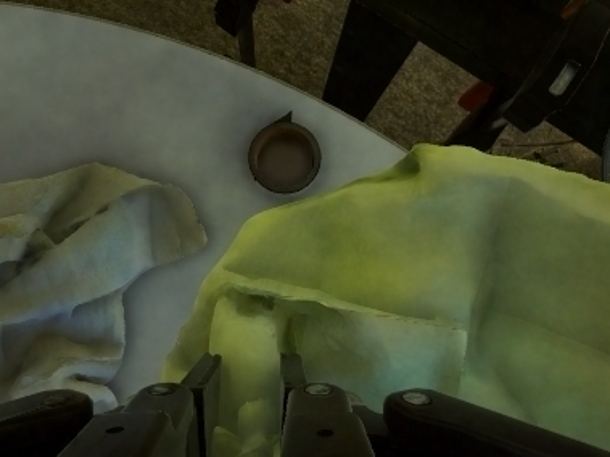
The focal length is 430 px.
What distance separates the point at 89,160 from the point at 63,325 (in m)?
0.12

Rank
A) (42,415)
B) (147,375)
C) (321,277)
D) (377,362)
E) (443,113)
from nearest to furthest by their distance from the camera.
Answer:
1. (42,415)
2. (377,362)
3. (321,277)
4. (147,375)
5. (443,113)

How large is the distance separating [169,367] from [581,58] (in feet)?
0.87

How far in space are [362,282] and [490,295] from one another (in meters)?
0.04

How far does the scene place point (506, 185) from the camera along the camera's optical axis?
134 mm

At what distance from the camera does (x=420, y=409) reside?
7.9 cm

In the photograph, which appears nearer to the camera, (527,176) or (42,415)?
(42,415)

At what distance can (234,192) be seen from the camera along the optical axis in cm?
30.2

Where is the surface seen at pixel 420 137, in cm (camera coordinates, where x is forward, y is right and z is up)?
(105.2, 27.7, 21.9)

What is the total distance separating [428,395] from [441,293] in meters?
0.05

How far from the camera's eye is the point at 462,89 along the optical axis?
1063 mm

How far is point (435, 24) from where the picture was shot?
0.962 ft

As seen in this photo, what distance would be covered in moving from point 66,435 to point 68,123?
28.0cm

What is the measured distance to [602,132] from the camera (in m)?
0.30

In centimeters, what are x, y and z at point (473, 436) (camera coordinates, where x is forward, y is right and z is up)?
(6.9, 2.6, -3.3)

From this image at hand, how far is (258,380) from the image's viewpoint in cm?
11.5

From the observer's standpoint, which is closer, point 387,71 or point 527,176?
point 527,176

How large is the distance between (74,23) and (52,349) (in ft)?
0.75

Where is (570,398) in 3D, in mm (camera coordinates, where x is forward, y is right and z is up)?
(123, 72, -46)

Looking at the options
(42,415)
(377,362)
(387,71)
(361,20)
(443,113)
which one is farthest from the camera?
(443,113)

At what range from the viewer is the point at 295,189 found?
28.3cm

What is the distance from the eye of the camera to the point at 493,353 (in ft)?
0.44

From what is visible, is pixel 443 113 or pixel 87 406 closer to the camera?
pixel 87 406
